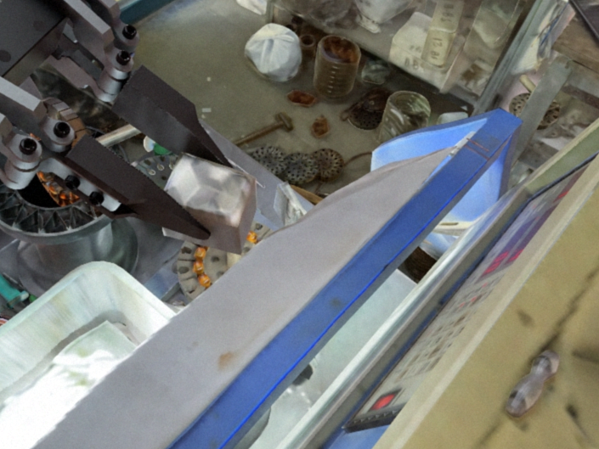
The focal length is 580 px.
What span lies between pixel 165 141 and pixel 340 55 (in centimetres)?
178.1

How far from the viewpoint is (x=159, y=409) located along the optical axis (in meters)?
0.348

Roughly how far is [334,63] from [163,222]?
68.88 inches

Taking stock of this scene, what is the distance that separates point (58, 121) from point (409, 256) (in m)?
1.503

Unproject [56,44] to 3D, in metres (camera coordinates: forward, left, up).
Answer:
(0.226, 0.097, 0.072)

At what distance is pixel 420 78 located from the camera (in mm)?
1908

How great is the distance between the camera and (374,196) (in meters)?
0.460

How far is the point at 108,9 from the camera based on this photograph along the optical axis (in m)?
0.216

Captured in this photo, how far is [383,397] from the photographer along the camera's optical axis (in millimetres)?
351

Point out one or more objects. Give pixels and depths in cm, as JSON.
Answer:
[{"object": "clear jar", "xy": [337, 80], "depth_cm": 193.6}, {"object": "grey perforated disc", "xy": [307, 167], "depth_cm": 181.0}, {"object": "metal block", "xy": [192, 177], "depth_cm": 22.8}]

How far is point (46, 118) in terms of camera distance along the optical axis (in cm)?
19.3

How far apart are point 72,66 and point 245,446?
257mm

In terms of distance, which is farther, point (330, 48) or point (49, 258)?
point (330, 48)

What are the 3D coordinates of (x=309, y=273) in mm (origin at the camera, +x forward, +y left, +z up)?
(409, -7, -35)

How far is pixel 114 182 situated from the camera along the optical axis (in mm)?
201

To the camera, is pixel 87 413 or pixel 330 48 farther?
pixel 330 48

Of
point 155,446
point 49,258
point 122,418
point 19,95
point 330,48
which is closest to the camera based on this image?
point 19,95

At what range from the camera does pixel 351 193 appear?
0.474 metres
